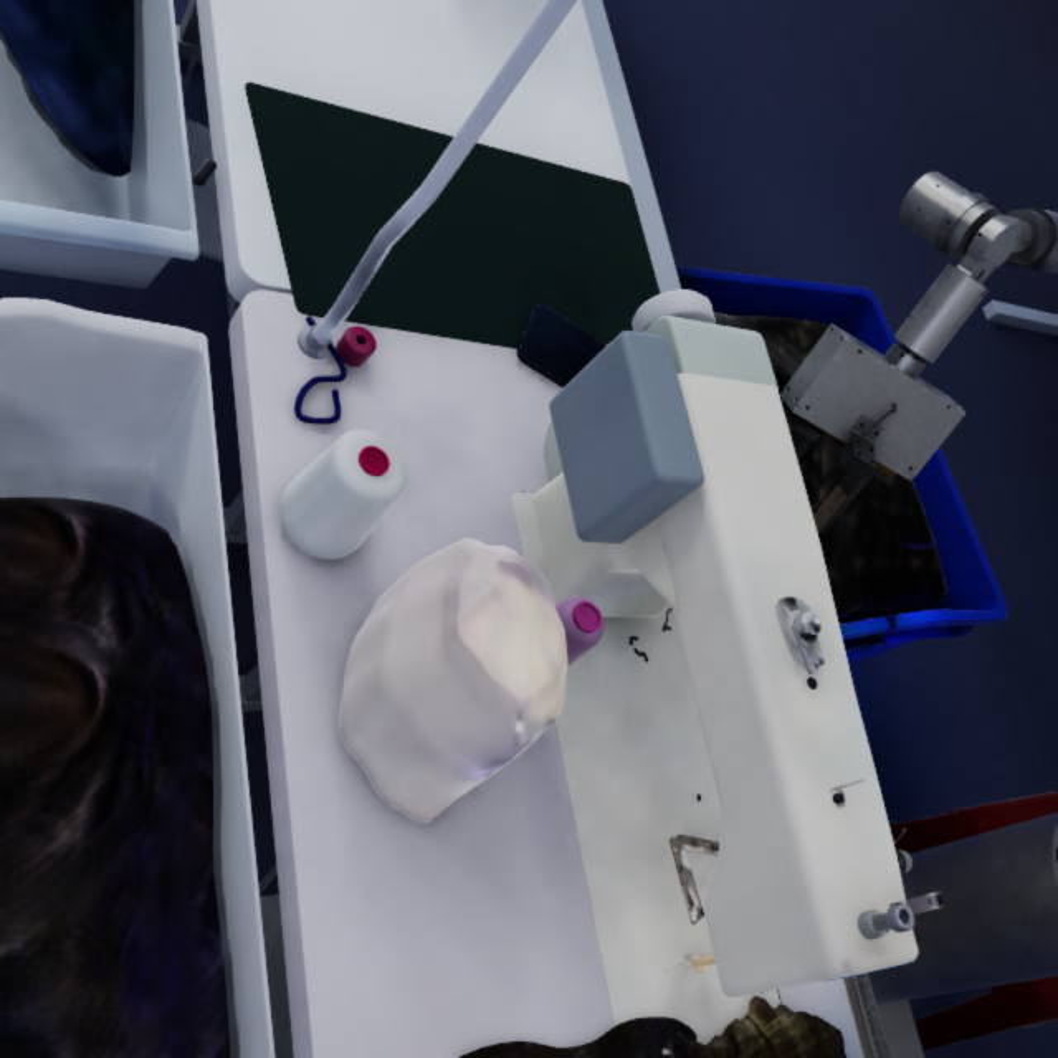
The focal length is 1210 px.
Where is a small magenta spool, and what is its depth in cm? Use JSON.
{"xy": [361, 339], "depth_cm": 112.3}
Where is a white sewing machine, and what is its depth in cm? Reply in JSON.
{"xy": [663, 516], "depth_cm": 101.6}
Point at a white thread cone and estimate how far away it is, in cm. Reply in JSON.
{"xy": [344, 505], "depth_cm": 96.0}
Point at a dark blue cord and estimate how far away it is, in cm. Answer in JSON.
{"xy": [309, 420], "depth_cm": 107.2}
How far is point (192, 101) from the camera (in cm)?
218.7
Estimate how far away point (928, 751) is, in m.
2.450
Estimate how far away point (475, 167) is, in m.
1.328
